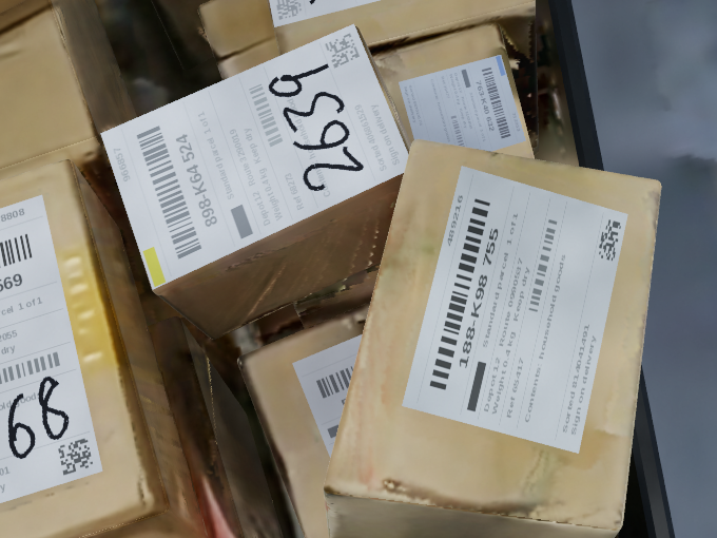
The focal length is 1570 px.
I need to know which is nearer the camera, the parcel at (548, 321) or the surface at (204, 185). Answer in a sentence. The parcel at (548, 321) is nearer.
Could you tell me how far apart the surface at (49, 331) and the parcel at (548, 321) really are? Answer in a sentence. I'd say 21.4 cm.
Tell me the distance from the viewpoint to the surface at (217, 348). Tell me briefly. About 92.2 cm.
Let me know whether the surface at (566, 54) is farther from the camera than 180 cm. No
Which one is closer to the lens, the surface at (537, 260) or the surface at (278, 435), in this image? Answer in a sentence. The surface at (537, 260) is nearer.
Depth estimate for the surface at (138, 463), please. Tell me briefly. Maybe 63.4 cm.
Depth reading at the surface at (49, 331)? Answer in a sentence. It's about 65.9 cm away.
